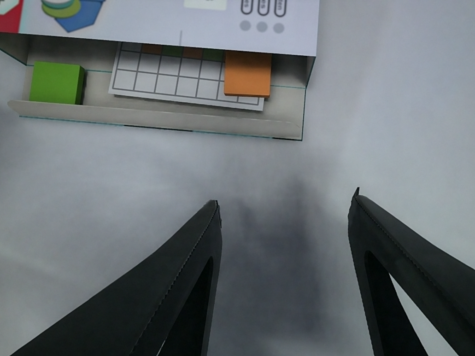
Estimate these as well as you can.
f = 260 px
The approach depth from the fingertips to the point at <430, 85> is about nine centimetres.
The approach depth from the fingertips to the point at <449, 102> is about nine centimetres.
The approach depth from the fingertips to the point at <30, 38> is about eleven centimetres.
